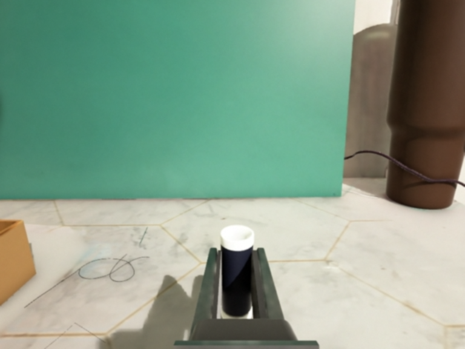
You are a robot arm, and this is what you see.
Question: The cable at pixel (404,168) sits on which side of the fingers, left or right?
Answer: Right.

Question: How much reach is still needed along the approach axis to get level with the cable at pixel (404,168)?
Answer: 18.9 cm.

